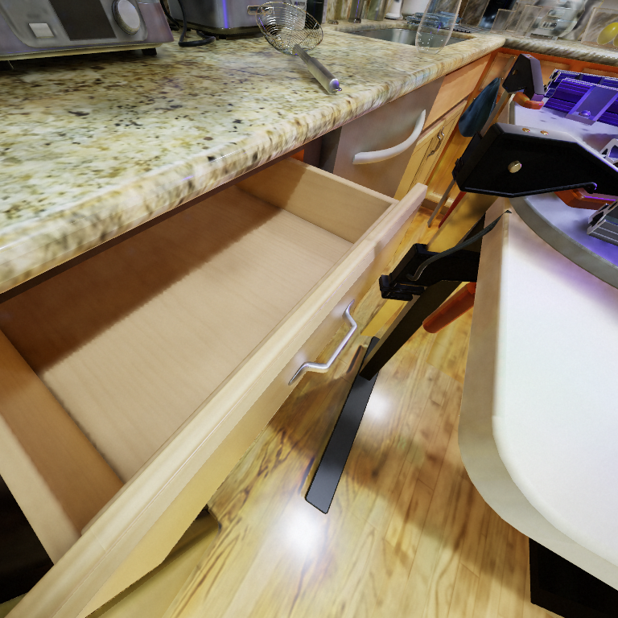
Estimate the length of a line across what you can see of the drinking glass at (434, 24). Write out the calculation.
Real size ~ 8.2 cm
Opposite edges: (420, 20), (452, 30)
Apparent size = sqrt((452 - 420)**2 + (30 - 20)**2) = 34 px
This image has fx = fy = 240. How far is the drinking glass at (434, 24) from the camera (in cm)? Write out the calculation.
Distance = focal length * real size / apparent size = 240 * 8.2 / 34 = 57.9 cm
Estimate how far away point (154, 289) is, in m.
0.33
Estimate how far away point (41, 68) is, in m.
0.33
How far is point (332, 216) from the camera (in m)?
0.41
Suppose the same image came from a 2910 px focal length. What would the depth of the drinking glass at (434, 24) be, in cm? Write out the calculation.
Distance = focal length * real size / apparent size = 2910 * 8.2 / 34 = 701.8 cm
